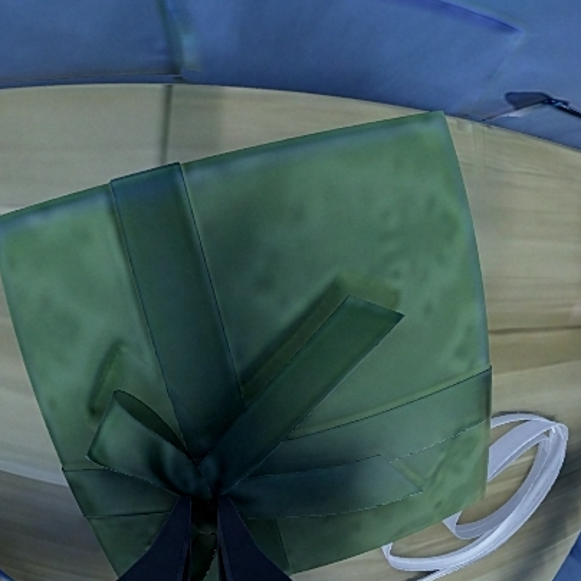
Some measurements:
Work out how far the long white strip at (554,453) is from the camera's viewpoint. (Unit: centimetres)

27.1

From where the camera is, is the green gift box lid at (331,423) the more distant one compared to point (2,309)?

no

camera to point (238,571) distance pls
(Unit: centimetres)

6.9

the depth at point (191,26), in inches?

5.5

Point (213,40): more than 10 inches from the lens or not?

no

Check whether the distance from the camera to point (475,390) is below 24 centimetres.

yes

